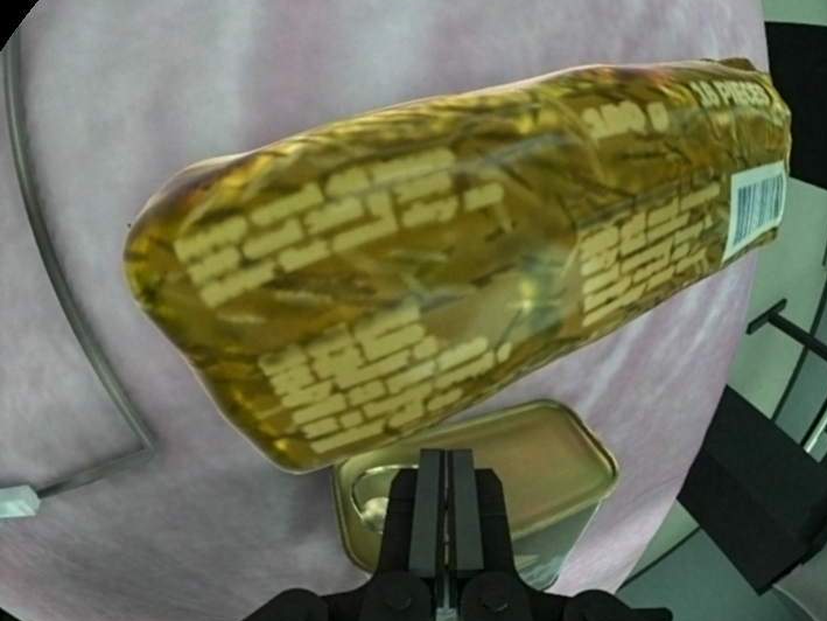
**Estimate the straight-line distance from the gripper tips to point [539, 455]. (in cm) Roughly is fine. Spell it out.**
four centimetres

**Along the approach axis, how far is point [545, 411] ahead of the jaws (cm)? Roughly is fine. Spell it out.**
five centimetres

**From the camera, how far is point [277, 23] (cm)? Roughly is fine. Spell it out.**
five centimetres

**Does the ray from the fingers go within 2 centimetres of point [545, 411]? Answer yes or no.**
no

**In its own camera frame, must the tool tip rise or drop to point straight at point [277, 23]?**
up

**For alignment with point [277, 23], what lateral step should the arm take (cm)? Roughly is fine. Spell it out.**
left four centimetres

